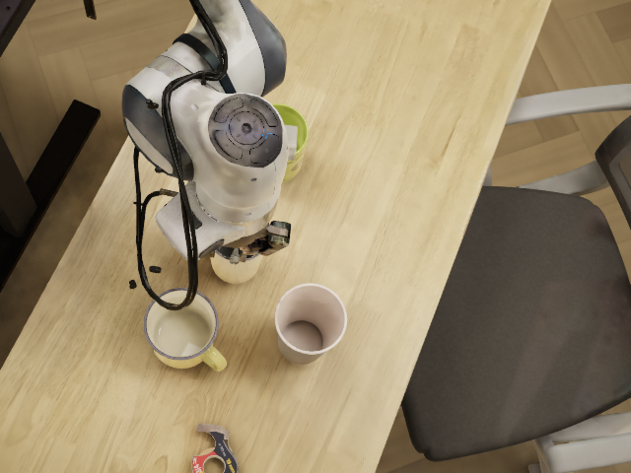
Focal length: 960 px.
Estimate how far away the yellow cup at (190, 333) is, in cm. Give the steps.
Actual span ≈ 9.0 cm
Opposite edges: (148, 342), (217, 329)
Apparent span = √((217 − 148)² + (342 − 329)²) = 70 px
Distance = focal length × actual span ÷ apparent span = 960 × 9.0 ÷ 70 = 123.4 cm
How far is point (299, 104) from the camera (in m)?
1.457
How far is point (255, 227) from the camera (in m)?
0.999
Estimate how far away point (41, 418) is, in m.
1.261
